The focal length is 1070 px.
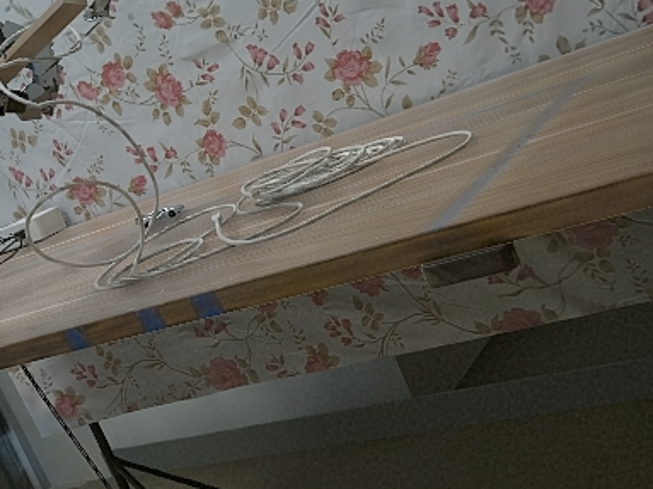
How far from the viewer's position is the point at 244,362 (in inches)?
76.96

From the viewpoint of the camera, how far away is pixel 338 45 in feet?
5.38

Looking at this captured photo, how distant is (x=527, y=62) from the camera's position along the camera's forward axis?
60.09 inches

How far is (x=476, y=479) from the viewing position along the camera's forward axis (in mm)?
2339

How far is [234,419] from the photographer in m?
2.98

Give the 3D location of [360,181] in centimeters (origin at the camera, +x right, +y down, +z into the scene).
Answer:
(3.7, -6.8, 115.8)

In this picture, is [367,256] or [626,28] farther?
[626,28]

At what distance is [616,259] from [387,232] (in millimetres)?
804

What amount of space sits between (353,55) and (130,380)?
2.763 ft

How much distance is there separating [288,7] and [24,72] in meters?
0.55

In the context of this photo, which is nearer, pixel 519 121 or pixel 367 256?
pixel 367 256

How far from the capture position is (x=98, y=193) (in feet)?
6.38

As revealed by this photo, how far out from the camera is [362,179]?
116.4cm

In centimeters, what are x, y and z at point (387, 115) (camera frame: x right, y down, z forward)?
(9.4, -19.9, 164.2)

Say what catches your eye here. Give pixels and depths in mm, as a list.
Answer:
- wooden bar [41, 29]: 1162 mm
- white cable [353, 169]: 1225 mm

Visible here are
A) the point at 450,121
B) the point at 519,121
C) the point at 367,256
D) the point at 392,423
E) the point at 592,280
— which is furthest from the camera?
the point at 392,423

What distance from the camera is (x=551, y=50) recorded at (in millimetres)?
1506

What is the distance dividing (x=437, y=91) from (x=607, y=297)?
15.72 inches
